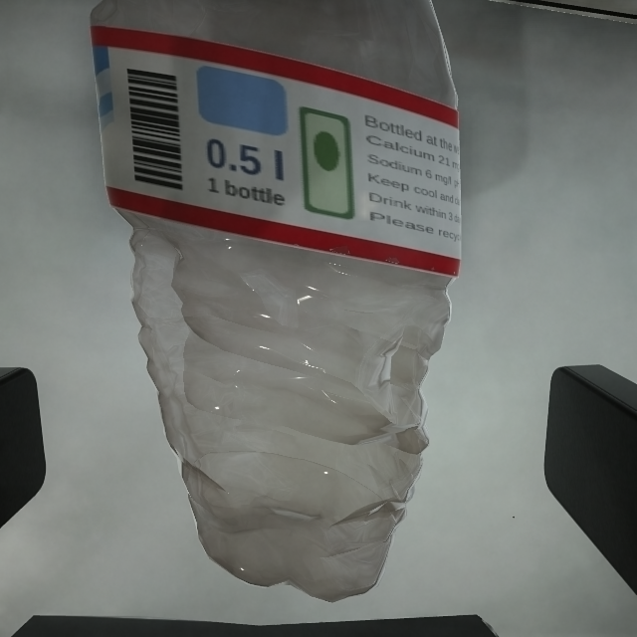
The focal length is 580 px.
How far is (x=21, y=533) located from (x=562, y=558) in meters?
0.17

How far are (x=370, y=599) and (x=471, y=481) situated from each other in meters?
0.05

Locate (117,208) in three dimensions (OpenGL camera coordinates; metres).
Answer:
(-0.044, 0.024, -0.126)

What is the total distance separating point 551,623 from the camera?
0.19 metres

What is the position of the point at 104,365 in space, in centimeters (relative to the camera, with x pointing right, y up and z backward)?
(-6.5, -1.4, -17.4)

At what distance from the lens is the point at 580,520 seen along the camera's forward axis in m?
0.09

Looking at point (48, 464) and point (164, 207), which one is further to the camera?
point (48, 464)

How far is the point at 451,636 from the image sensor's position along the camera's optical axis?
36 mm

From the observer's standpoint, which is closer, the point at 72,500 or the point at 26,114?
the point at 26,114

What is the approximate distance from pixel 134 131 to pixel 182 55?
1.8 centimetres

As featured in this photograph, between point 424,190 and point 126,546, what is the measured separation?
0.477ft

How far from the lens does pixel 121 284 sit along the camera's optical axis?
170mm

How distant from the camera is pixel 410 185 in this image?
12.1 centimetres

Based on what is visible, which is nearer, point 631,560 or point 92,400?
point 631,560

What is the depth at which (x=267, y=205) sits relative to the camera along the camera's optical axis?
115 millimetres

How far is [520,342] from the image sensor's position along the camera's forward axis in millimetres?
174

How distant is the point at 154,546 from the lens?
0.610 feet
